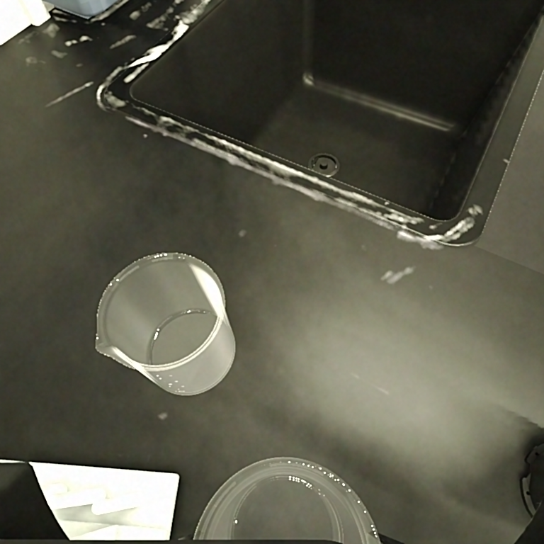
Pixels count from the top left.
the tall beaker seen at [155, 325] side-to-side offset from the jaws (millimeters; use signs: + is left):
100
the tall beaker seen at [155, 325] vertical displacement from gripper boresight, wrist camera (millimeters; use signs: + is up):
5
forward distance from the gripper tips along the tool axis to the tall beaker seen at [155, 325] (millimeters):
184
